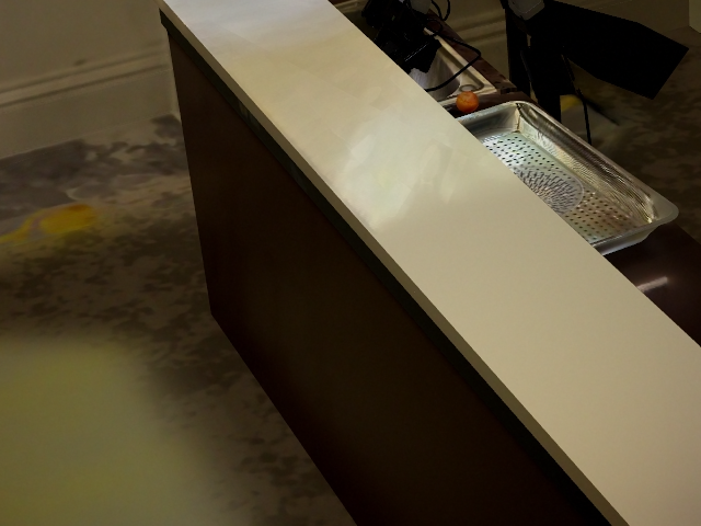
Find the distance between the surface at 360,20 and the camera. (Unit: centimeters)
472 cm
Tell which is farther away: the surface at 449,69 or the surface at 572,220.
the surface at 449,69
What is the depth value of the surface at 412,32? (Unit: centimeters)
411 cm
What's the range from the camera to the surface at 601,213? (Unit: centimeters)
380 cm
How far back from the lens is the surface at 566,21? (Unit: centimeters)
574 cm
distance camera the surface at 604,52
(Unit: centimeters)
555 cm
